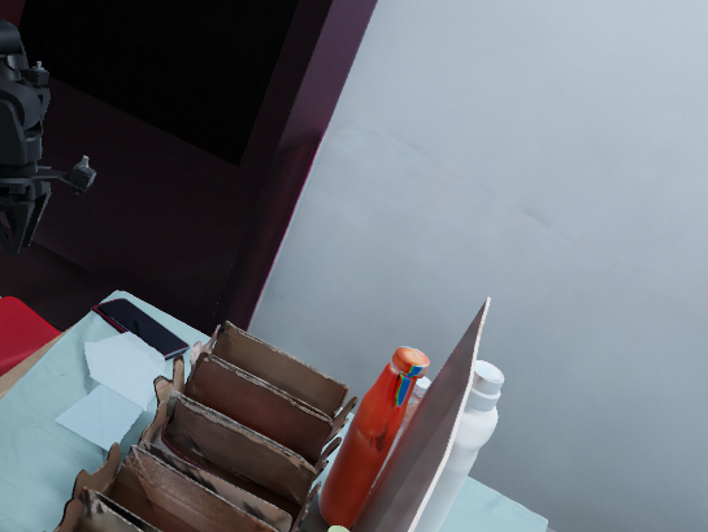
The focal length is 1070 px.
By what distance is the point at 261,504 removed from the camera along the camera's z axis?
4.170 ft

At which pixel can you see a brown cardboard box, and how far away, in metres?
(302,390), 1.594 metres

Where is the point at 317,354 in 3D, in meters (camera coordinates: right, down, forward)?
(-0.086, 0.203, 2.499)

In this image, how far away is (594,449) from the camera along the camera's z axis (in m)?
2.389

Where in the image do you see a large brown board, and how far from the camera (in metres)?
(407, 489), 1.219 metres

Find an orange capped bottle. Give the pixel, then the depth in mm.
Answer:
(383, 416), 1511 mm

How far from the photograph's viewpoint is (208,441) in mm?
1392

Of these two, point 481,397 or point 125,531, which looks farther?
point 481,397

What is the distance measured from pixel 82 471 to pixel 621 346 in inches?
54.60

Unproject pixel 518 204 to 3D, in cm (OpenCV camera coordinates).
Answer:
(33.5, -12.7, 224.6)

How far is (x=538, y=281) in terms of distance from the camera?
7.519 ft

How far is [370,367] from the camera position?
8.109 ft

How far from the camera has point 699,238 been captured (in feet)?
7.127

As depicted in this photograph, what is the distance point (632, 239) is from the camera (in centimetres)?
220.9

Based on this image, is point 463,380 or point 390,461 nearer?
point 463,380

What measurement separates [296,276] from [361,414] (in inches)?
36.73

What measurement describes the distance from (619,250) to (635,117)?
27.2 centimetres

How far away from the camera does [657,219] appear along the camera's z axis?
218.0 cm

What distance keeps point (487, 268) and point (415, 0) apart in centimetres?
58.1

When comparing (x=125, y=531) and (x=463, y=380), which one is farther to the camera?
(x=463, y=380)
